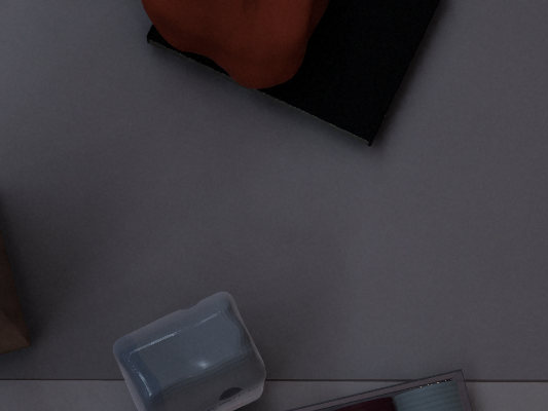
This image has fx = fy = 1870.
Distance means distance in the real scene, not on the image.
Distance between pixel (253, 10) and pixel (28, 165) please
Answer: Around 17.7 centimetres
depth of pixel (14, 252)
Answer: Around 116.2 centimetres
From the camera, how far is pixel (201, 12)?
Answer: Around 112.5 centimetres
Pixel (163, 306) is how far from the camera?
Answer: Around 115.8 centimetres
